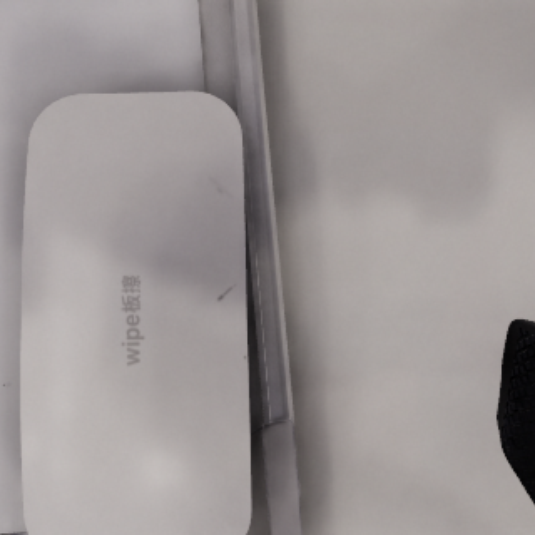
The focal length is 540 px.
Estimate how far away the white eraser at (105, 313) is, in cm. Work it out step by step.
Actual size ≈ 5.9 cm
Endpoints: (22, 313), (247, 313)
Size in the image = 247 − 22 = 225 px
Distance = focal length × actual size / size in the image = 540 × 5.9 / 225 = 14.2 cm
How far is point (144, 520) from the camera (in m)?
0.140
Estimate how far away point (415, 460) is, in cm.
18.0
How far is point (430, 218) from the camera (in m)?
0.187
